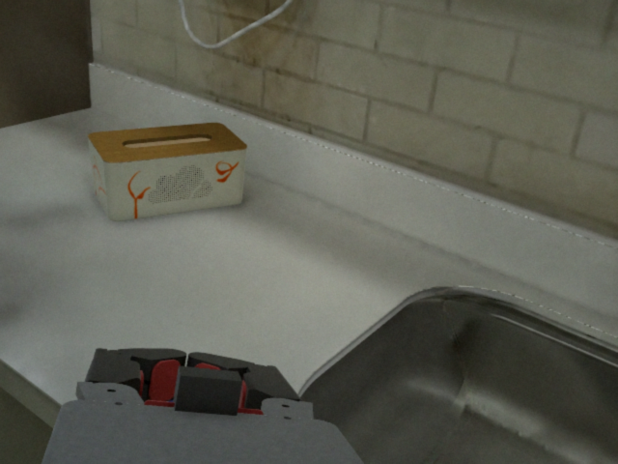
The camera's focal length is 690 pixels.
By my estimate, the white tissue box at (170, 192) is 1.041 meters from the camera.
Measured from the camera, the slotted wooden lid at (118, 153) is 1.004 meters away.
Comparing how far the white power cable at (190, 33) and the spot at pixel (527, 373) are from the camera, the farther is the white power cable at (190, 33).
The z-distance from the camera to the spot at pixel (410, 365) is 0.991 meters.
The spot at pixel (352, 450) has a depth from the camera of 0.420 meters.
